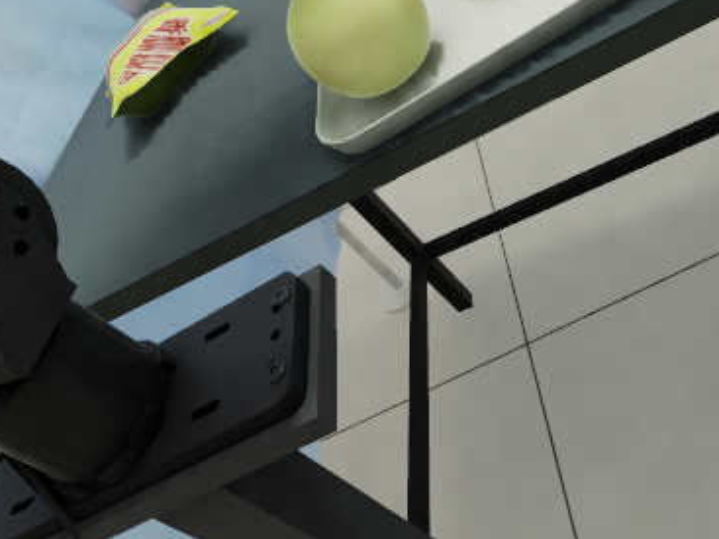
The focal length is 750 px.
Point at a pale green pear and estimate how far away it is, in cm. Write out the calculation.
Location: (365, 6)
Edges: (288, 26), (430, 26)
Size in the image = 430 - 288 = 142 px
Real size ~ 7.8 cm
Distance from the camera = focal length * real size / size in the image = 750 * 7.8 / 142 = 41.2 cm
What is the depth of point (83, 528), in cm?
31.4
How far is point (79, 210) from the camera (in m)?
0.624
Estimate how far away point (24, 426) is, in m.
0.282
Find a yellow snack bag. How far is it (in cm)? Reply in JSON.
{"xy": [163, 46], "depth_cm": 65.2}
